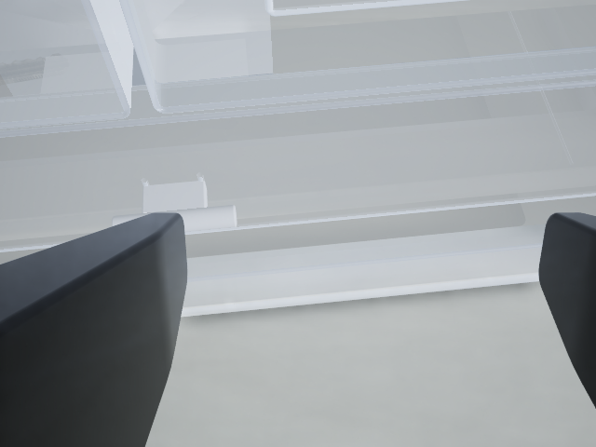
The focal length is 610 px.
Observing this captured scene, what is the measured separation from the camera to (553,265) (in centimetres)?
8.2

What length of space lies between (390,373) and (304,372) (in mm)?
33

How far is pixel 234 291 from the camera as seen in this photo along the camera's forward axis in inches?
9.60

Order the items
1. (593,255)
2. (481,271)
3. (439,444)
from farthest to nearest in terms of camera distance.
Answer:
(481,271)
(439,444)
(593,255)

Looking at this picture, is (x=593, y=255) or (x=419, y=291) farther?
(x=419, y=291)

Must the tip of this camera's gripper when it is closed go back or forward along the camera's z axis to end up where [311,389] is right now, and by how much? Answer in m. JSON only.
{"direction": "forward", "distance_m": 0.146}

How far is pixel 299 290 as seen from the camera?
0.800ft

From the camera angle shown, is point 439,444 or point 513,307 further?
point 513,307

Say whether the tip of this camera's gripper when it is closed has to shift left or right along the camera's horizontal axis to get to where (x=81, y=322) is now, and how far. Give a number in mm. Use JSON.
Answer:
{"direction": "left", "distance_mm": 27}

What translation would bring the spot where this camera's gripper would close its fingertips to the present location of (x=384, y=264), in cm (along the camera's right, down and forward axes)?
(2.6, 1.2, 16.3)

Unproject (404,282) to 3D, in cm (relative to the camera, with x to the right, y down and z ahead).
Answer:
(4.3, 2.4, 24.5)

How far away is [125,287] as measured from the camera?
0.199 feet

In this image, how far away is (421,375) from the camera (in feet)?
0.773

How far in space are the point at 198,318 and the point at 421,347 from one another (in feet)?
0.293

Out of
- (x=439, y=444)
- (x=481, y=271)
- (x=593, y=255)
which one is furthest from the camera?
(x=481, y=271)

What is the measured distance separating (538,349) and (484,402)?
0.032 m

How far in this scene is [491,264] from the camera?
0.249 metres

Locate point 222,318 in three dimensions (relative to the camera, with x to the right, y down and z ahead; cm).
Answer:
(-3.1, 3.9, 24.8)

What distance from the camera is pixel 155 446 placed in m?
0.223

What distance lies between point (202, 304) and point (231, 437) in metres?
0.051

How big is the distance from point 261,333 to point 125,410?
7.26 inches

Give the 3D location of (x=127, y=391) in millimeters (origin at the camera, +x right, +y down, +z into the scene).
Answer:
(-17, 17, 62)

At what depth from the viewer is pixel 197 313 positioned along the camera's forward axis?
0.807 feet

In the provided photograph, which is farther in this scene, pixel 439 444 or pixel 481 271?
pixel 481 271

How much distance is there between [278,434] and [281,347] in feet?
0.108

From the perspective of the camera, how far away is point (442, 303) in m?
0.251

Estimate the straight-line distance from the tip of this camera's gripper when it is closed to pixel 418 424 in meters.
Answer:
0.160
